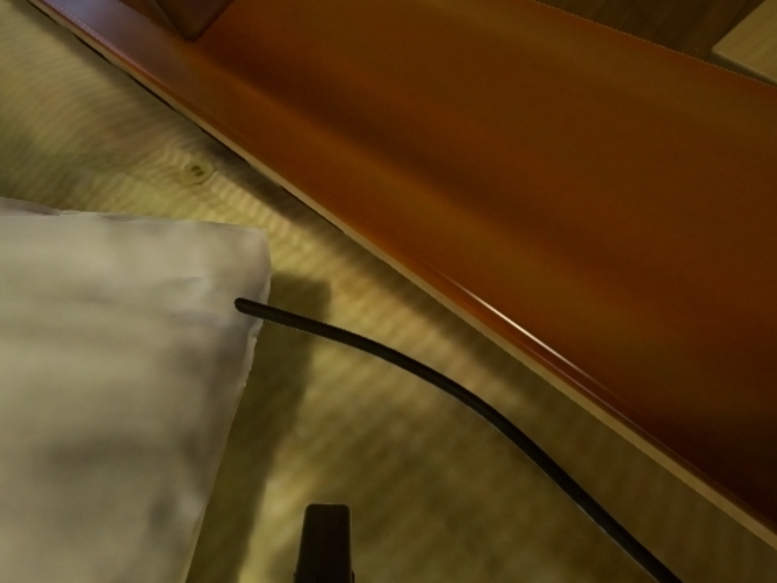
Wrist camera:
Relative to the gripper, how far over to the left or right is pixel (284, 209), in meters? Left by 0.030 meters
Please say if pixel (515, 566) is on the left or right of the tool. Right
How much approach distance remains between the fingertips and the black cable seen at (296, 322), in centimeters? 1.4 centimeters
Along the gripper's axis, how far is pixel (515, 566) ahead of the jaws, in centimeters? 2.2 centimeters
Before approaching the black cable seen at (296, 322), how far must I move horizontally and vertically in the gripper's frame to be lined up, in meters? Left by 0.010 meters, up by 0.055 meters
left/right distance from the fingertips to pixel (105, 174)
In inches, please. Left by 5.6 inches
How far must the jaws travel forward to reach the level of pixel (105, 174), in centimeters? 14.8 centimeters
